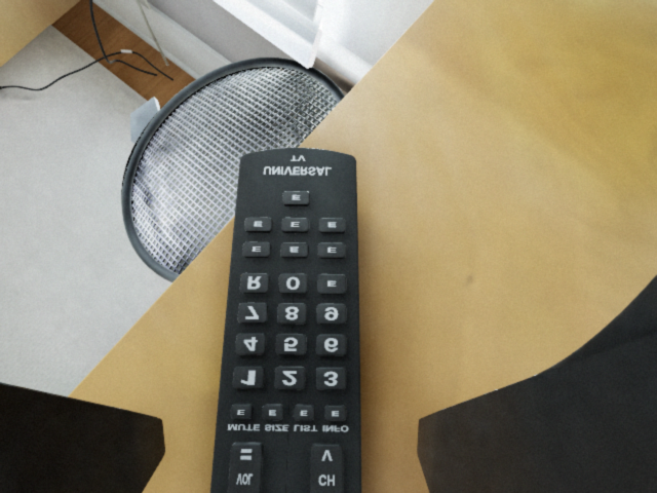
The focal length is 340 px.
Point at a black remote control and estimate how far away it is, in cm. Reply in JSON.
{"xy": [311, 291], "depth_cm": 12.6}
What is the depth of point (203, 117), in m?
0.55
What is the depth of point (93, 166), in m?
1.01
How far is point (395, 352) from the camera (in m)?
0.14
